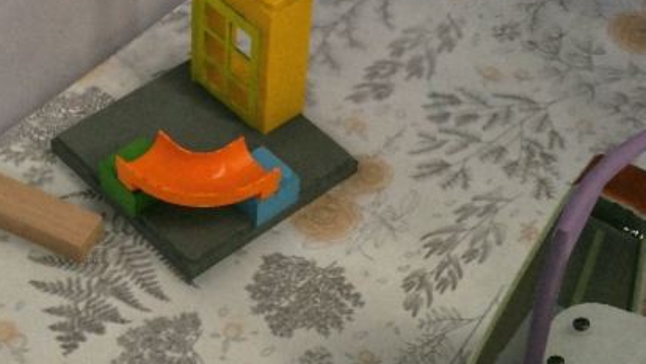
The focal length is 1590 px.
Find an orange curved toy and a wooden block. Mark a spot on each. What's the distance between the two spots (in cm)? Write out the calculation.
Orange curved toy: pixel (165, 163), depth: about 87.9 cm
Wooden block: pixel (55, 228), depth: about 87.4 cm
Offset in the image plane: about 7.0 cm
Depth offset = 87.9 - 87.4 = 0.5 cm
Straight-line distance = sqrt(offset in the image plane^2 + depth offset^2) = sqrt(7.0^2 + 0.5^2) = 7.0 cm
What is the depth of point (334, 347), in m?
0.845
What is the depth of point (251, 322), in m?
0.855
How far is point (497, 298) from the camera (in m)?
0.871
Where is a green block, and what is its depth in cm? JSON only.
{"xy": [126, 196], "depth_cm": 88.2}
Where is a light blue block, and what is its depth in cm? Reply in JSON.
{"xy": [264, 157], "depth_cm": 88.9}
